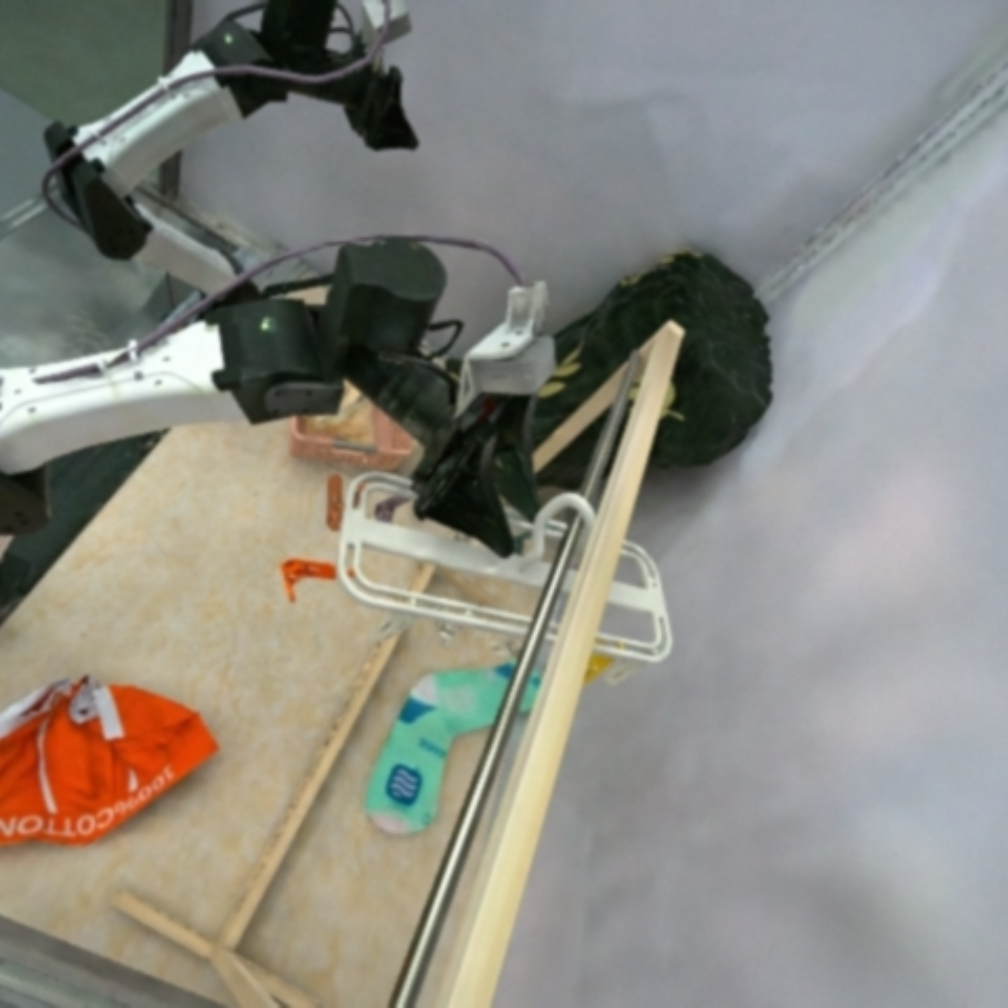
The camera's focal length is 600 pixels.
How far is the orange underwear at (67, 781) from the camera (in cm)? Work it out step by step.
Real size: about 18.2 cm
Edge pixels: (21, 699), (99, 837)
Size in the image = sqrt((99 - 21)^2 + (837 - 699)^2) = 159 px
Distance from the camera = focal length * real size / size in the image = 600 * 18.2 / 159 = 68.7 cm
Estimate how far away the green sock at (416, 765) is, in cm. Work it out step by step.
Real size: about 27.3 cm
Edge pixels: (378, 827), (475, 670)
Size in the image = sqrt((475 - 378)^2 + (827 - 670)^2) = 185 px
Distance from the camera = focal length * real size / size in the image = 600 * 27.3 / 185 = 88.5 cm
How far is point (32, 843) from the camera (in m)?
0.666
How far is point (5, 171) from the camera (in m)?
1.107
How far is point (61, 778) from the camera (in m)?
0.692
